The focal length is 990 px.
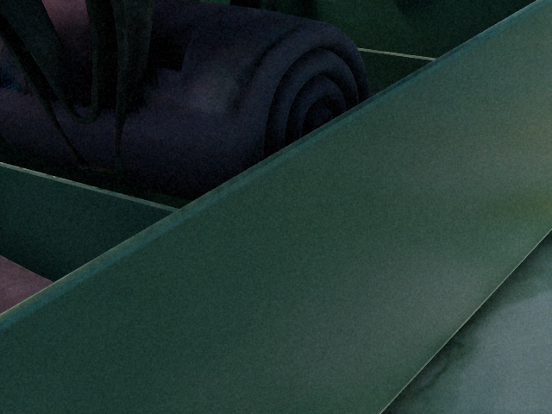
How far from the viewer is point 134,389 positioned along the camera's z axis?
0.513ft

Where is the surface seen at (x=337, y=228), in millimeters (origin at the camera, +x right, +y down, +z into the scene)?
(13, 4, 201)

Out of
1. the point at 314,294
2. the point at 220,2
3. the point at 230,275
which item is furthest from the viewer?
the point at 220,2

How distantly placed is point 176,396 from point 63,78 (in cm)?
8.2

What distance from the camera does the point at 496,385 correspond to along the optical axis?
10.17 inches

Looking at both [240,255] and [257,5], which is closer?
[240,255]

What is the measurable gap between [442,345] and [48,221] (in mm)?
112

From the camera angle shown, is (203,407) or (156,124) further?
(156,124)

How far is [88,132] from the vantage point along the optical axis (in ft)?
0.704

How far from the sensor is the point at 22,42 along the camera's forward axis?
217 millimetres

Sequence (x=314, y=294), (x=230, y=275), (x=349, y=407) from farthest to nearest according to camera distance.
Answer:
(x=349, y=407) > (x=314, y=294) > (x=230, y=275)

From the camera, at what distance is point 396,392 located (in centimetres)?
24.9

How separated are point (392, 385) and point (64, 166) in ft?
0.319

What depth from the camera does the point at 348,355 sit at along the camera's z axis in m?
0.220

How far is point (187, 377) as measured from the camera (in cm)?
16.8

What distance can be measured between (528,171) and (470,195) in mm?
43

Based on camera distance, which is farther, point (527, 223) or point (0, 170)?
point (527, 223)

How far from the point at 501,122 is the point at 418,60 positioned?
0.122 feet

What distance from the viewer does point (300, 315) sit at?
197mm

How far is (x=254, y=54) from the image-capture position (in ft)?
0.643

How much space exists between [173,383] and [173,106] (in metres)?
0.061

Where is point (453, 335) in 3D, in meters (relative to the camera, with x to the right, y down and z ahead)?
(0.049, 0.036, 0.275)

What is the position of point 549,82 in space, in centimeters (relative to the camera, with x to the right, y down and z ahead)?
(8.1, -3.7, 29.1)
